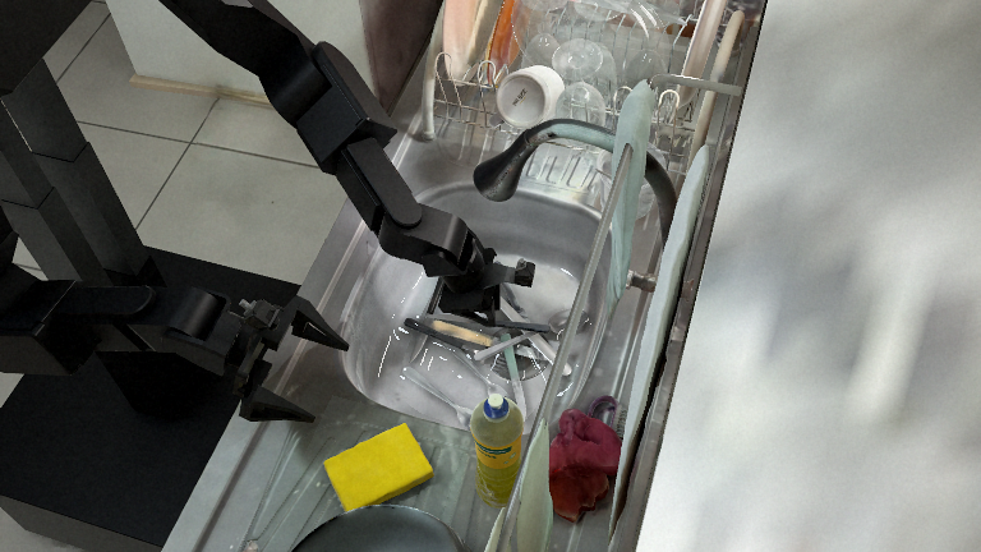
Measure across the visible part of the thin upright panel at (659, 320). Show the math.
Real size ≈ 34.1 cm
Edge pixels: (612, 536), (698, 149)
Size in the image = sqrt((698 - 612)^2 + (536 - 149)^2) = 396 px
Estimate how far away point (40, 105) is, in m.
1.362
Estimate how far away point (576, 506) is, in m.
1.147
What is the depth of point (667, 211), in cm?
106.1
